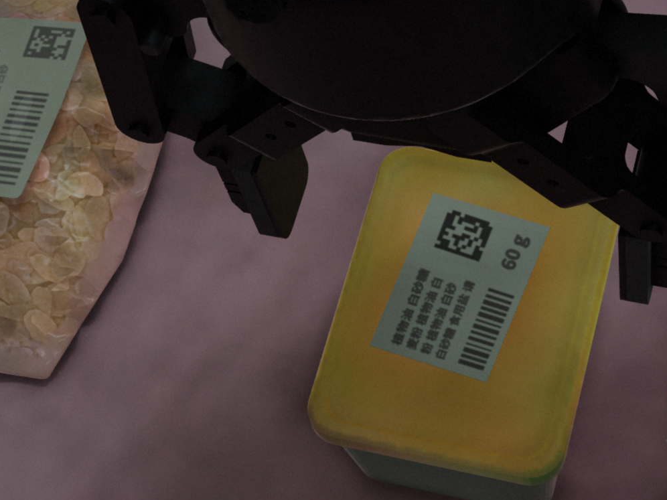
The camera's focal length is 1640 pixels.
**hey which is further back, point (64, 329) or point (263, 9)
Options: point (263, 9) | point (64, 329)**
point (64, 329)

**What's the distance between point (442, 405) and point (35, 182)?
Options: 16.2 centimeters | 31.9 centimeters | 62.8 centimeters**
16.2 centimeters

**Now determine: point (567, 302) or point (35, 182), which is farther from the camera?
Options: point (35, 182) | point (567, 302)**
point (35, 182)

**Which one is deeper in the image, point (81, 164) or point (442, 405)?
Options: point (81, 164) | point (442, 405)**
point (81, 164)

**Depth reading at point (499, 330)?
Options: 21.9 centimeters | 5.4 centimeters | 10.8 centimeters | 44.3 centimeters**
44.3 centimeters

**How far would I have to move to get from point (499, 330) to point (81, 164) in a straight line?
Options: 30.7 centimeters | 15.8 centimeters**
15.8 centimeters

